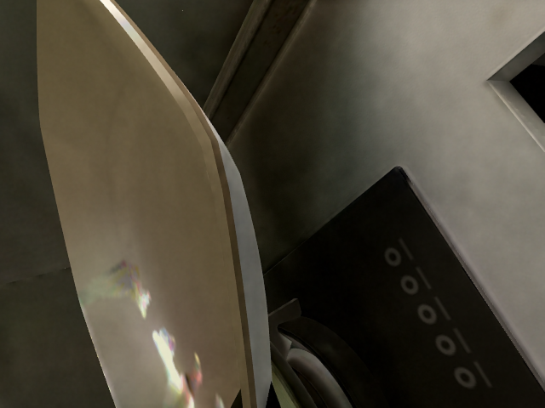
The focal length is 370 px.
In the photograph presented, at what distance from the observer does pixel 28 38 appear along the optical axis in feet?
0.83

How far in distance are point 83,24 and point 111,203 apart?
0.332 feet

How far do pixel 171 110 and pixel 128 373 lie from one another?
155mm

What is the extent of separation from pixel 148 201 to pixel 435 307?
22.7 centimetres

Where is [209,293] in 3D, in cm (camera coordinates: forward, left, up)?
(13.1, 2.2, -3.2)

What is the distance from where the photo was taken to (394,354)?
0.32 meters

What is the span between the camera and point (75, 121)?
0.19 meters

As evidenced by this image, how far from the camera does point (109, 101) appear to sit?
6.38 inches

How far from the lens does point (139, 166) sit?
0.540 feet

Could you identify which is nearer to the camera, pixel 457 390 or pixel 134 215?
pixel 134 215

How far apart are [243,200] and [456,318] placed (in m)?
0.26

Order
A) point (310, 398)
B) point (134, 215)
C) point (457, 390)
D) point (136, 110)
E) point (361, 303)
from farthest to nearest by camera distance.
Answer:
point (361, 303) → point (457, 390) → point (310, 398) → point (134, 215) → point (136, 110)

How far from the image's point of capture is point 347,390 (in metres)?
0.32

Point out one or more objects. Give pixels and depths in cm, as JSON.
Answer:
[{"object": "dish", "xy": [185, 291], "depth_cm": 15.1}]

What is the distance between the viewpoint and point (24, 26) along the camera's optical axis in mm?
246

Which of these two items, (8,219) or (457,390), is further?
(8,219)

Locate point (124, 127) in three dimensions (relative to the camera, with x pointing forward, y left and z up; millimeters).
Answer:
(164, 66, 34)

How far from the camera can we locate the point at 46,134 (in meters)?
0.20
